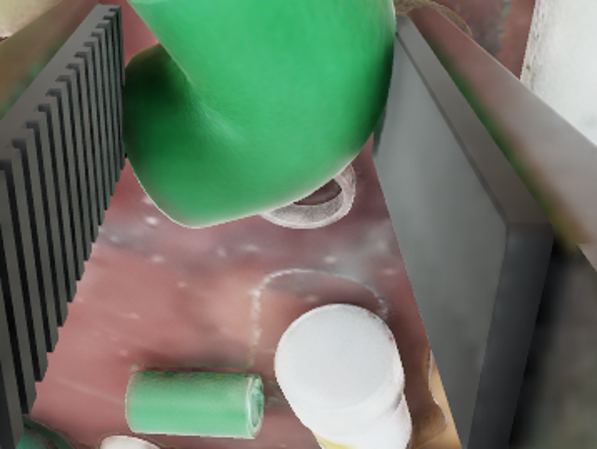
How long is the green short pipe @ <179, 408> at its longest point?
4.5 centimetres.
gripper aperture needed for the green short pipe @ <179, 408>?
2.0 centimetres.
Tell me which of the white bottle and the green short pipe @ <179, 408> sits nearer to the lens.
The white bottle.
